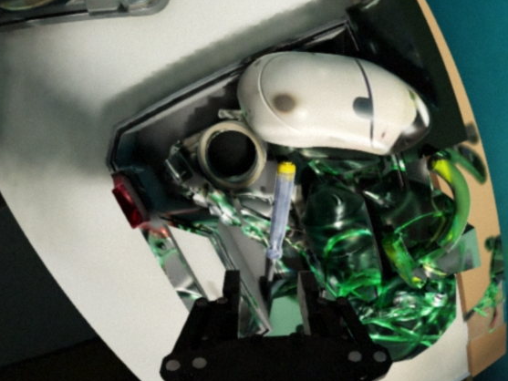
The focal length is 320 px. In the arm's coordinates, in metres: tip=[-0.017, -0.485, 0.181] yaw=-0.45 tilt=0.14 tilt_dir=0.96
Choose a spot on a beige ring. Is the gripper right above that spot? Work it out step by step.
Beige ring: at (222, 184)
Spot straight below the gripper: (260, 223)
Error right in the picture ~ -0.029 m
Error up in the picture ~ 0.041 m
Picture right, in the arm's axes = (cos(yaw), sin(yaw)) = (cos(-0.45), sin(-0.45)) = (0.900, -0.435)
Picture up, in the arm's axes = (-sin(yaw), cos(yaw)) = (0.435, 0.900)
Move = error right * picture right + error up * picture up = -0.029 * (0.900, -0.435) + 0.041 * (0.435, 0.900) = (-0.008, 0.050) m
New position = tip + move = (-0.017, -0.485) + (-0.008, 0.050) = (-0.025, -0.435) m
Length of the move = sqrt((-0.008)**2 + 0.050**2) = 0.051 m
Lined up (within 0.02 m)? 0.051 >= 0.02, so no
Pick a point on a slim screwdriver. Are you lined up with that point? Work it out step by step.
Slim screwdriver: at (273, 248)
Spot straight below the gripper: (260, 223)
Error right in the picture ~ 0.011 m
Error up in the picture ~ -0.017 m
Picture right, in the arm's axes = (cos(yaw), sin(yaw)) = (cos(-0.45), sin(-0.45)) = (0.900, -0.435)
Picture up, in the arm's axes = (-sin(yaw), cos(yaw)) = (0.435, 0.900)
Move = error right * picture right + error up * picture up = 0.011 * (0.900, -0.435) + (-0.017) * (0.435, 0.900) = (0.003, -0.020) m
New position = tip + move = (-0.017, -0.485) + (0.003, -0.020) = (-0.014, -0.505) m
Length of the move = sqrt(0.003**2 + (-0.020)**2) = 0.02022 m
Lined up (within 0.02 m)? 0.02022 >= 0.02, so no
